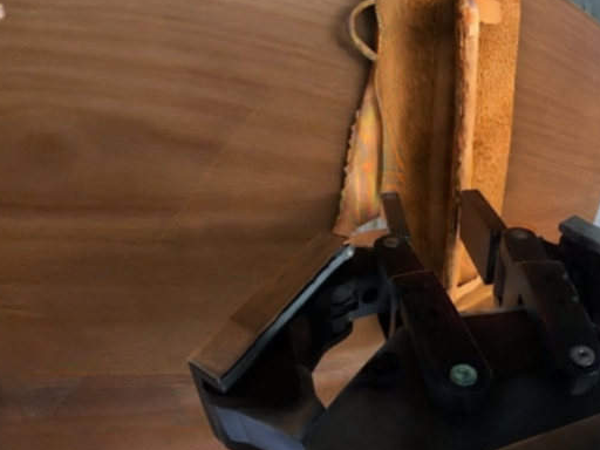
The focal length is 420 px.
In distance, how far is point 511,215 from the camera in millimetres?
244

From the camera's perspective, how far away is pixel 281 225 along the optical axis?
0.181 meters

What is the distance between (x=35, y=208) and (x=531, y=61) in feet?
0.825

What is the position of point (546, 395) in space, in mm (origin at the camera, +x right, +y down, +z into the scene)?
(46, 34, 67)

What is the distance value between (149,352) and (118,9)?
0.463ft

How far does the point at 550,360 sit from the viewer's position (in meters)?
0.070

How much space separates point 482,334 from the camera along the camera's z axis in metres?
0.086

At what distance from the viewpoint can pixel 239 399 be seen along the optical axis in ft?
0.261

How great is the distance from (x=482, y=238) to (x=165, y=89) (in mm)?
122

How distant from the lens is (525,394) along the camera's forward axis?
69mm

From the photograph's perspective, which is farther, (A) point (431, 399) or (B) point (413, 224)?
(B) point (413, 224)

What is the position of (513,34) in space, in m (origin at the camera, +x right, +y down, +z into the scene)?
(0.104, -0.093, 0.175)

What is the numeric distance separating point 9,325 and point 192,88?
0.408 feet

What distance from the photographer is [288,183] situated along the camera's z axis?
0.174 meters

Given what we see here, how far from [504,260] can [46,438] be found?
22.7 cm

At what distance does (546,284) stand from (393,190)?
0.345 feet

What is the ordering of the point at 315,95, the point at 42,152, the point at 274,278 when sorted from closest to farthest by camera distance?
1. the point at 274,278
2. the point at 42,152
3. the point at 315,95

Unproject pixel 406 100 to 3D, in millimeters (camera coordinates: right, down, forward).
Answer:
(44, -53, 170)

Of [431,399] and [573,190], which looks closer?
[431,399]

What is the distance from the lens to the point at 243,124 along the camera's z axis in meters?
0.156

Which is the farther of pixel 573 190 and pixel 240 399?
pixel 573 190

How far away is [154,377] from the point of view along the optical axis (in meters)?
0.187

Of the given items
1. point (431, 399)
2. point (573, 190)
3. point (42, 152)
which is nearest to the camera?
point (431, 399)
